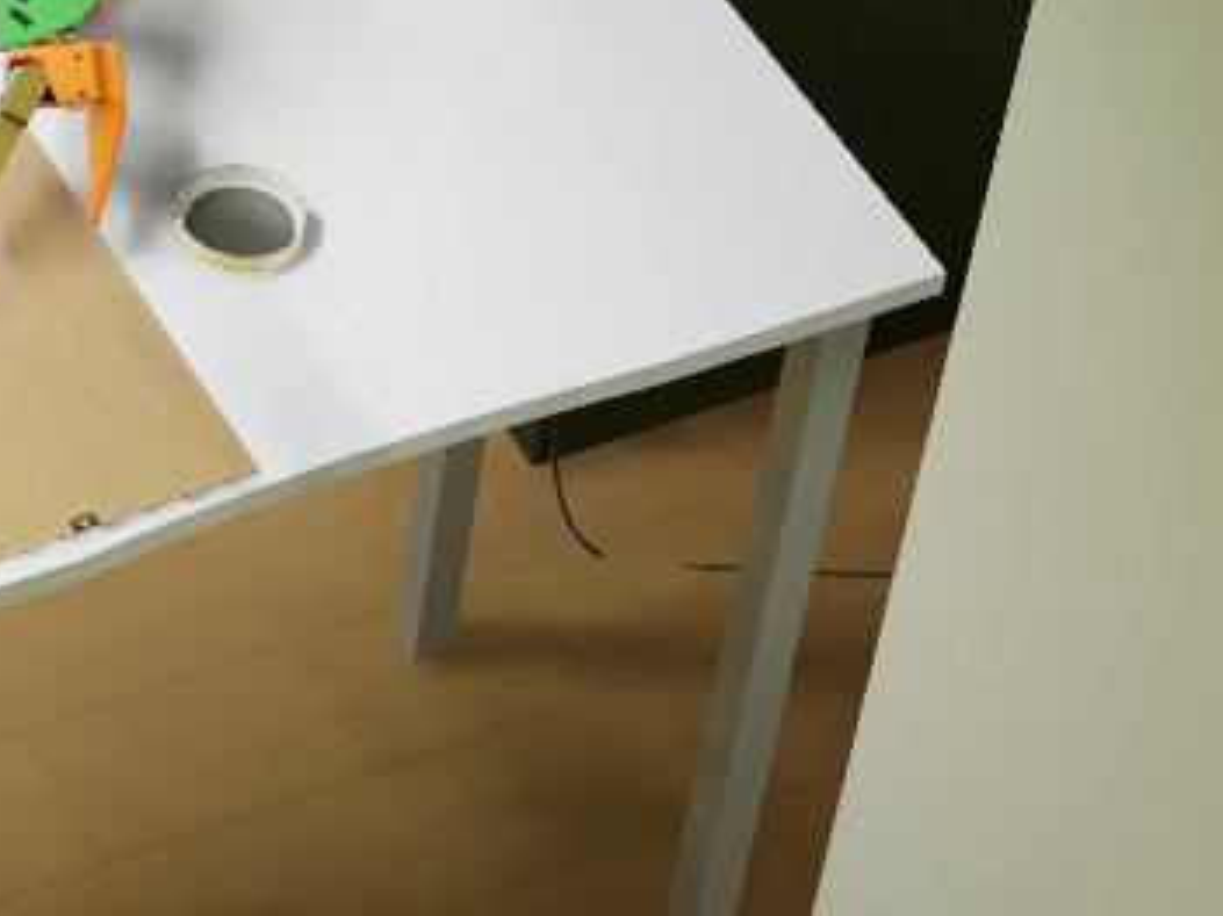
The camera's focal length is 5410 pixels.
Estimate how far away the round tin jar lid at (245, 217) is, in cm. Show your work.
Actual span ≈ 7.3 cm
Edge pixels: (178, 217), (305, 217)
Span in pixels = 305 − 178 = 127 px
Distance from the camera = focal length × actual span / span in pixels = 5410 × 7.3 / 127 = 311.0 cm
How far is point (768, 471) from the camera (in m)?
3.218
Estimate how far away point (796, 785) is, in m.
3.737
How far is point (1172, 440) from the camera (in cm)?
216.9
